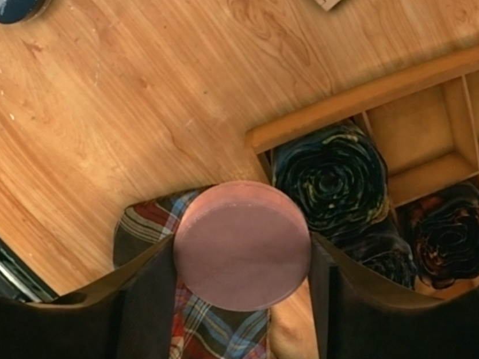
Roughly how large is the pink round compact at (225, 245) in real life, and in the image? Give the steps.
Real span ~ 5.3 cm
Endpoints: (173, 245), (310, 245)
Span in the image = 310 - 173 = 137 px
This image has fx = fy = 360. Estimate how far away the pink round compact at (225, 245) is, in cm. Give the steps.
Depth = focal length * real span / span in the image = 360 * 5.3 / 137 = 13.9 cm
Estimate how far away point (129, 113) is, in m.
0.283
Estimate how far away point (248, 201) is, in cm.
12.6
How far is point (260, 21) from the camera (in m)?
0.243
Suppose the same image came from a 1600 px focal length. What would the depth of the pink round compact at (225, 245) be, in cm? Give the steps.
Depth = focal length * real span / span in the image = 1600 * 5.3 / 137 = 61.9 cm
